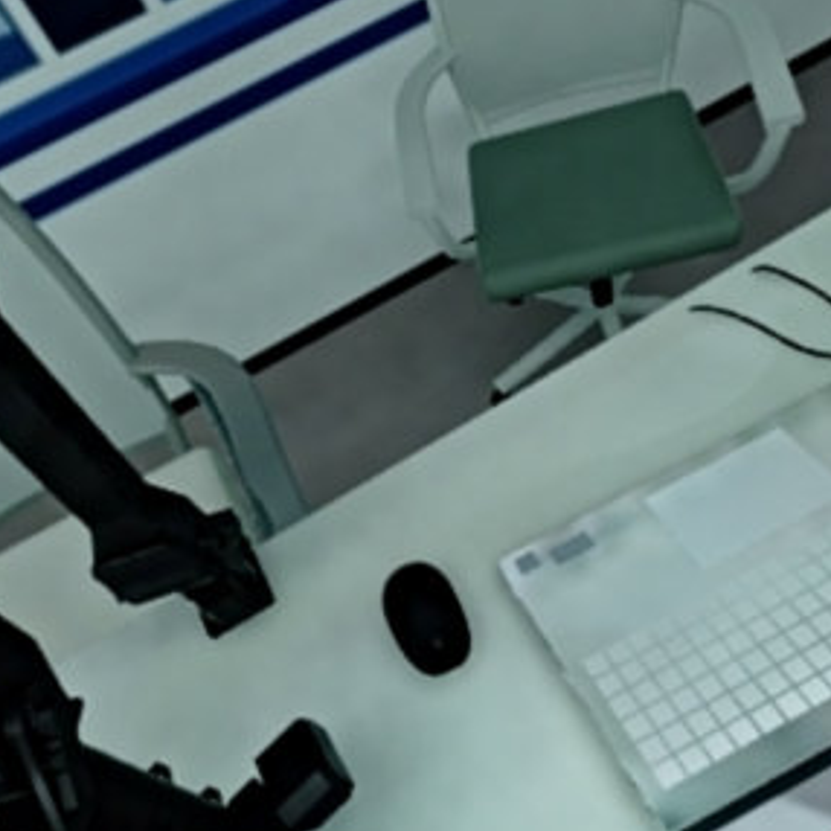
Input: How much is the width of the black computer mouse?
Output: 0.06 m
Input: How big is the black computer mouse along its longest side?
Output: 0.10 m
